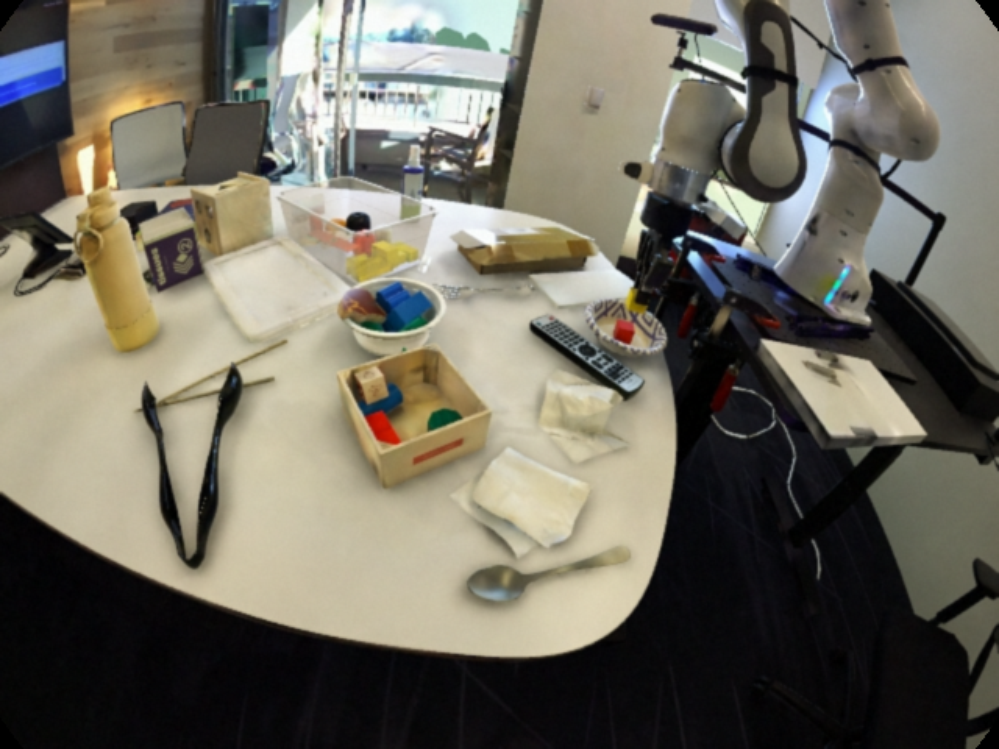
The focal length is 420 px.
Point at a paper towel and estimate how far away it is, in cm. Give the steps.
Position in the image: (536, 503)
Edges: (490, 463), (570, 535)
Span in pixels = √((570 - 490)² + (535 - 463)²) = 108 px
True span ≈ 11.3 cm
Depth = focal length × true span / span in pixels = 420 × 11.3 / 108 = 43.9 cm
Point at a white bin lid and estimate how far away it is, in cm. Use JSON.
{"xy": [277, 283], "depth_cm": 67.2}
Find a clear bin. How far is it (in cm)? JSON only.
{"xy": [328, 237], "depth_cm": 68.8}
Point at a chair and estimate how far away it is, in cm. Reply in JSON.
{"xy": [885, 646], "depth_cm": 49.9}
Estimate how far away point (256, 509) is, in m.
0.37
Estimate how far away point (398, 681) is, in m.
0.82
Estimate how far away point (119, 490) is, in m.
0.33
